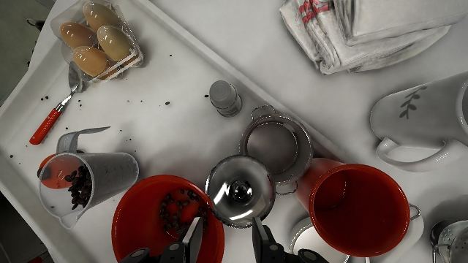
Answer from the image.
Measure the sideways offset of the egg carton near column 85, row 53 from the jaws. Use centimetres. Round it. 21 left
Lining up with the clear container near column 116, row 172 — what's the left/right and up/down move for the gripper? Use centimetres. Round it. 17 left, 4 up
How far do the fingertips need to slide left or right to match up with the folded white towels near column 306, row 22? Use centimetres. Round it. 11 right
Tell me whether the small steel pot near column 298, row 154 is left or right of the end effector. right
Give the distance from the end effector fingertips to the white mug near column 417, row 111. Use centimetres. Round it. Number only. 23
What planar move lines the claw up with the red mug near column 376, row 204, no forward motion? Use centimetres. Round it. 17 right, 1 up
